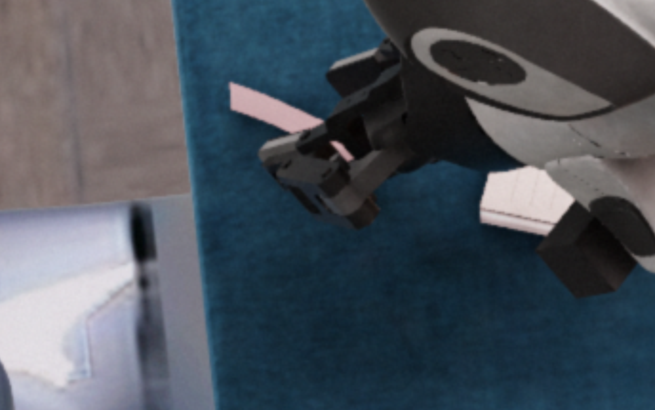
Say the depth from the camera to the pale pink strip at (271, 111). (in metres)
1.33
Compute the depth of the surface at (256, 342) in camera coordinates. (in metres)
1.28
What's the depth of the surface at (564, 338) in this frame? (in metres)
1.28
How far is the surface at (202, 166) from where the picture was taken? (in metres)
1.33
